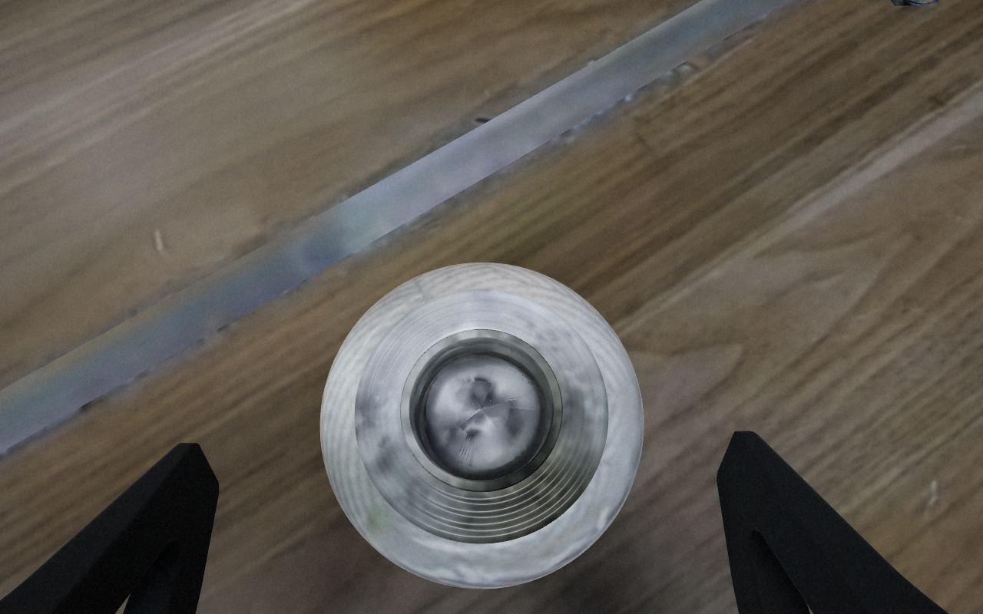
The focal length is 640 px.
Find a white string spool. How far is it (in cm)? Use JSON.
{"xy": [431, 404], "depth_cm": 9.4}
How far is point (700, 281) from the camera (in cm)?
20.6
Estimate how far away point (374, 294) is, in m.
0.205
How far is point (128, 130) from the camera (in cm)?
22.3
